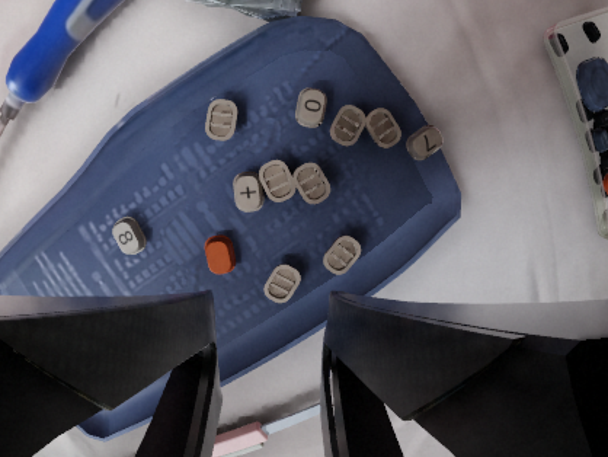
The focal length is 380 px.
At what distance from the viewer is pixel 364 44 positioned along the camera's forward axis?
104 mm

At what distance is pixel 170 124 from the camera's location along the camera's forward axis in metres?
0.10

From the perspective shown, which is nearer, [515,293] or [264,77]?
[264,77]

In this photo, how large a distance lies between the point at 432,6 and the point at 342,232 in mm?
81

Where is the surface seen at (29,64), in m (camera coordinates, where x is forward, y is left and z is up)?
(0.082, 0.080, 0.046)

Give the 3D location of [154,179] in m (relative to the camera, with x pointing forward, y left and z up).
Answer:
(0.105, 0.044, 0.014)

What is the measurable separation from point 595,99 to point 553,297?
78 mm

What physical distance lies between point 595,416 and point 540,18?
0.504 feet

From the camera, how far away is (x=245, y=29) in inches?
4.05

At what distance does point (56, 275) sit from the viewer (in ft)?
0.35

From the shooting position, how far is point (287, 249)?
113 mm

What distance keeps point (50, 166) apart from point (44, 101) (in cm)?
2.2

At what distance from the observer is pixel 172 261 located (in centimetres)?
11.0

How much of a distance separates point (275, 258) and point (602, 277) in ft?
0.47

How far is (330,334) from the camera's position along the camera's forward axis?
0.198ft

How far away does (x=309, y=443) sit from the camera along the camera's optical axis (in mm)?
127

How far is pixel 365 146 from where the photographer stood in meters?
0.11

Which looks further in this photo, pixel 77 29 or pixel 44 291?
pixel 44 291

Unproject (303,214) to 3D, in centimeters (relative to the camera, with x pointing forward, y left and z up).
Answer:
(11.1, 0.0, 0.4)

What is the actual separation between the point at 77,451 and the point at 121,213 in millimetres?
109
